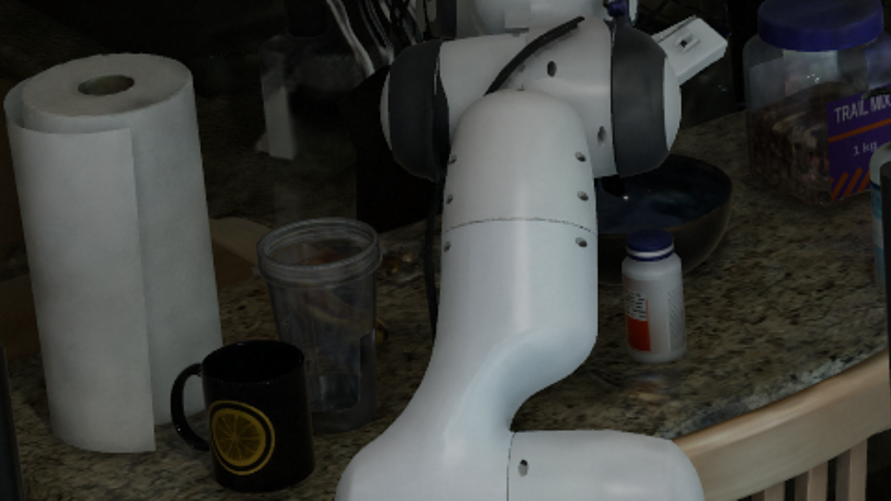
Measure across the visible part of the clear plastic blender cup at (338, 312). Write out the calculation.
True size: about 17.0 cm
Opposite edges: (303, 219), (376, 412)
Size in the image = sqrt((376 - 303)^2 + (412 - 219)^2) = 206 px
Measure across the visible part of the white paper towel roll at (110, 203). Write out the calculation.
True size: about 33.0 cm
Opposite edges: (94, 55), (139, 452)
Size in the image = sqrt((139 - 94)^2 + (452 - 55)^2) = 400 px
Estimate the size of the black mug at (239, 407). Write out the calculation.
True size: about 12.4 cm
Opposite edges: (233, 343), (249, 493)
Size in the image = sqrt((249 - 233)^2 + (493 - 343)^2) = 151 px
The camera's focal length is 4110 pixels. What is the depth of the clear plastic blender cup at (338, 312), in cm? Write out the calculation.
Distance = focal length * true size / size in the image = 4110 * 17.0 / 206 = 339.2 cm
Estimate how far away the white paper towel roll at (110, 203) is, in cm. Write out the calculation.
Distance = focal length * true size / size in the image = 4110 * 33.0 / 400 = 339.1 cm
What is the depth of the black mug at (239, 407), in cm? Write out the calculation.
Distance = focal length * true size / size in the image = 4110 * 12.4 / 151 = 337.5 cm
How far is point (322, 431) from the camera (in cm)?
336.0
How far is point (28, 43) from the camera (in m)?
4.59
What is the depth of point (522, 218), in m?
2.85
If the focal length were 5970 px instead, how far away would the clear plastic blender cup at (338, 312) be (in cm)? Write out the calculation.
Distance = focal length * true size / size in the image = 5970 * 17.0 / 206 = 492.7 cm
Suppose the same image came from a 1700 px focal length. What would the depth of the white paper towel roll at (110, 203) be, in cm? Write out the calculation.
Distance = focal length * true size / size in the image = 1700 * 33.0 / 400 = 140.2 cm
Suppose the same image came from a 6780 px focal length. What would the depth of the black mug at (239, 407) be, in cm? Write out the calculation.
Distance = focal length * true size / size in the image = 6780 * 12.4 / 151 = 556.8 cm
